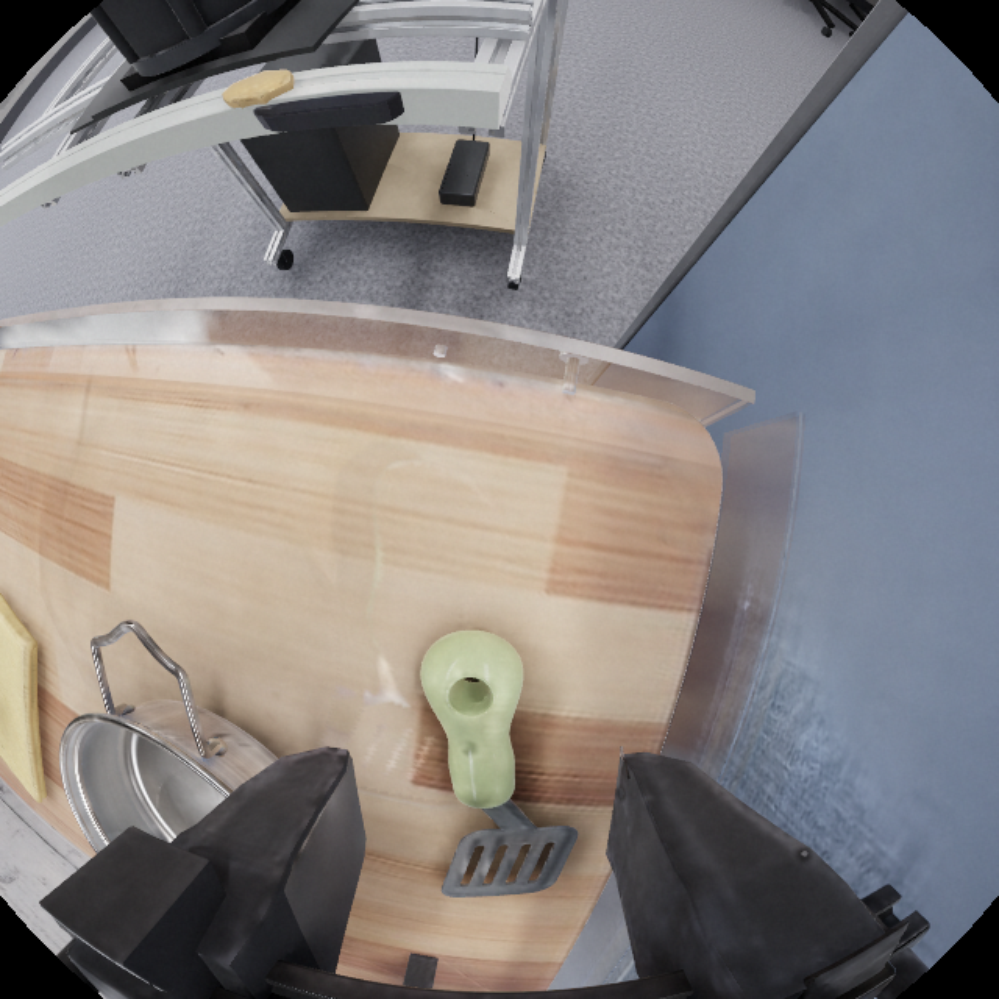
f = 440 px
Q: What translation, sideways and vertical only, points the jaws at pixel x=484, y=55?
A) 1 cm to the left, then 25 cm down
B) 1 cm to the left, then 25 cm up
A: B
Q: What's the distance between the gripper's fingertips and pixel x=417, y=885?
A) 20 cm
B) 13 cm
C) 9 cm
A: C
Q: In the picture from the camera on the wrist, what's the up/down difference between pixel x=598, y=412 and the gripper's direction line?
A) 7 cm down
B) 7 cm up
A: B
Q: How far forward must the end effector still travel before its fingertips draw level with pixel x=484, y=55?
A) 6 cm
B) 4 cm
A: A
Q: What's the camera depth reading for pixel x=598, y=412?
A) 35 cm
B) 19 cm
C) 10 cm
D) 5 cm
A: C
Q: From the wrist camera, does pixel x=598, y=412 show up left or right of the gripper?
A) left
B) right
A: B
